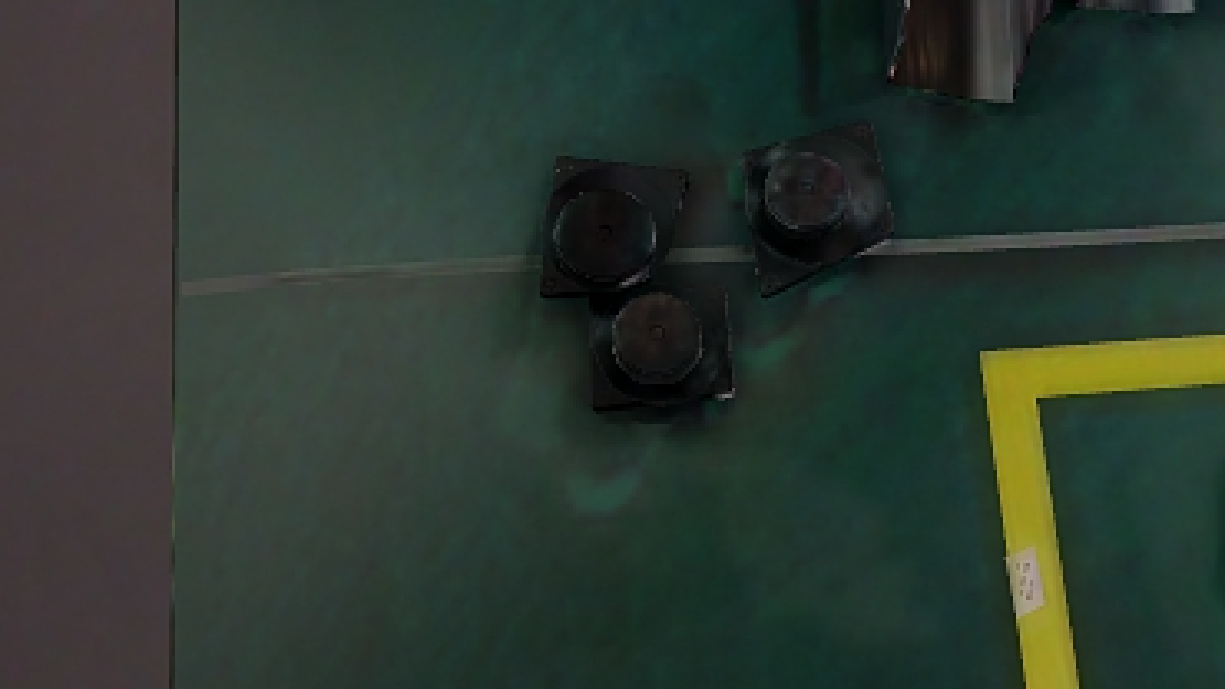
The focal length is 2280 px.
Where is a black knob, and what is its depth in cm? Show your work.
Location: (630, 349)
Endpoints: (590, 351), (731, 339)
Apparent size = sqrt((731 - 590)**2 + (351 - 339)**2) = 142 px
Real size ~ 5.8 cm
Depth = focal length * real size / apparent size = 2280 * 5.8 / 142 = 93.1 cm
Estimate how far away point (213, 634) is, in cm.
89.3
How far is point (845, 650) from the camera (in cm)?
90.0
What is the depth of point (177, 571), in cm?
90.1
